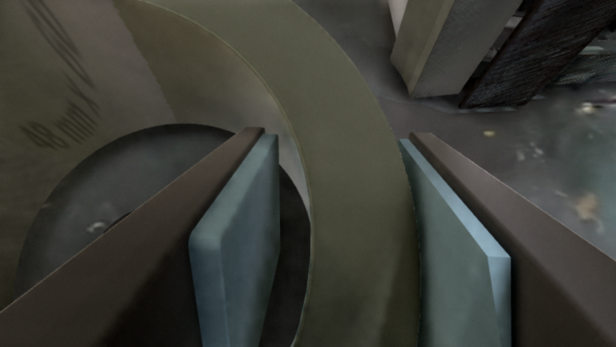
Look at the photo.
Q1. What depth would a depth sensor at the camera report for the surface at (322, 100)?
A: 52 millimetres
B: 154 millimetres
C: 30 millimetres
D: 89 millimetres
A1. A

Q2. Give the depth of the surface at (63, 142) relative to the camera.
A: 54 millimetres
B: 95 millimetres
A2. B

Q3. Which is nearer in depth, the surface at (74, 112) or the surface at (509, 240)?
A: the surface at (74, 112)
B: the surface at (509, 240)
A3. B

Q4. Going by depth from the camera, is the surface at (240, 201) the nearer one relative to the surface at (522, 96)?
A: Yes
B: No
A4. A

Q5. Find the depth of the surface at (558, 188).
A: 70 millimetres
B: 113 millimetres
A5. B

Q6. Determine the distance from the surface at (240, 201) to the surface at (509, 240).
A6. 27 millimetres

